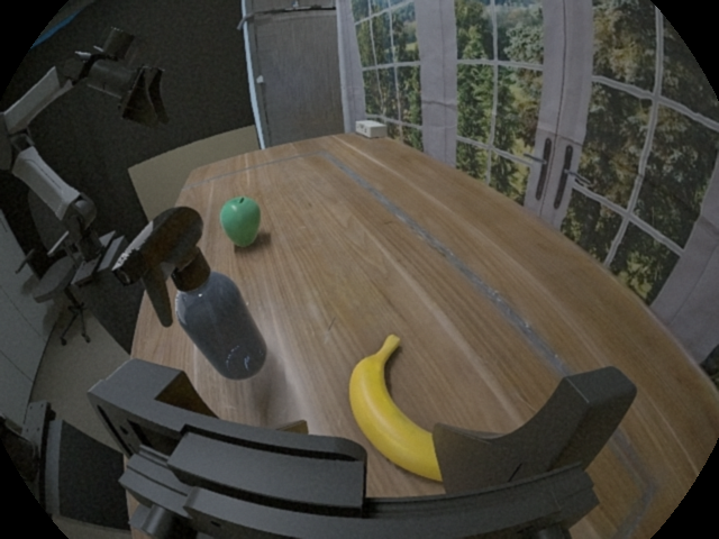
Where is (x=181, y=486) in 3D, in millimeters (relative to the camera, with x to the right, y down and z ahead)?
(-28, 34, 27)

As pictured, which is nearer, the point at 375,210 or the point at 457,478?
the point at 457,478

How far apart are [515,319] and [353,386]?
20.9 cm

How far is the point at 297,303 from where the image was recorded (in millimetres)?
329

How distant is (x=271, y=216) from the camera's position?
0.503m

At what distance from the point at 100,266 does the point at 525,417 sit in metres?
0.793

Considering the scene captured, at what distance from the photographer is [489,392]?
226mm

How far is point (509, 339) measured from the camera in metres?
0.270

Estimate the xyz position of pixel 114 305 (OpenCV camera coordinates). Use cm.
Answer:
(-59.9, 8.9, 47.3)

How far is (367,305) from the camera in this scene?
0.322m

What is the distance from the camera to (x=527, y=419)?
198mm

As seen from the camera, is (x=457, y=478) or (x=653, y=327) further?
(x=653, y=327)

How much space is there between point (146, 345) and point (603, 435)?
0.421 meters

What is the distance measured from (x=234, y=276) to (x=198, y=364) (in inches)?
5.84

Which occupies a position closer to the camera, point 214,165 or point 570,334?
point 570,334

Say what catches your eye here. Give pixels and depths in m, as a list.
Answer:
- green toy apple (236,224): 0.383 m
- white box (365,130): 0.924 m
- yellow toy banana (391,442): 0.174 m
- spray bottle (234,359): 0.215 m

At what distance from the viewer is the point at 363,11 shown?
67.1 cm

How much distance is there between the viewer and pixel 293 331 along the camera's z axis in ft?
0.974
